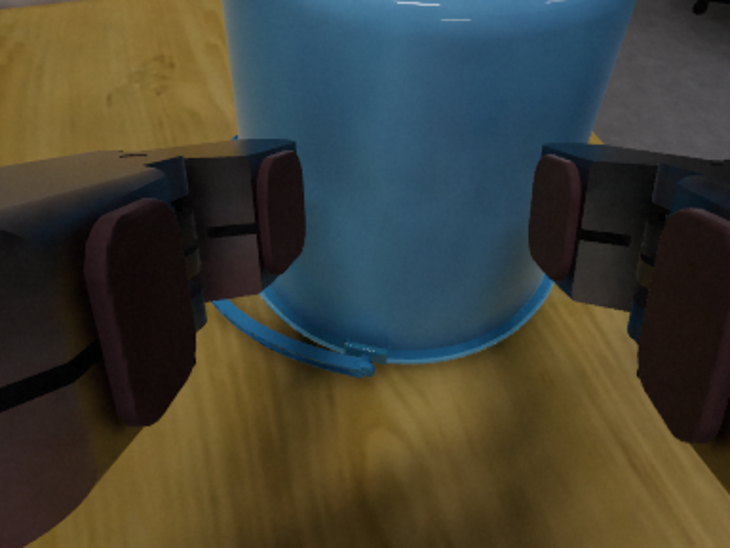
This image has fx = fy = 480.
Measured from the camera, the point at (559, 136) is 17 centimeters away.
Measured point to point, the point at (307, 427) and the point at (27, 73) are 36 centimeters apart.
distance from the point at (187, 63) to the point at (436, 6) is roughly 33 centimeters
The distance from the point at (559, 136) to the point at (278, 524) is 19 centimeters.
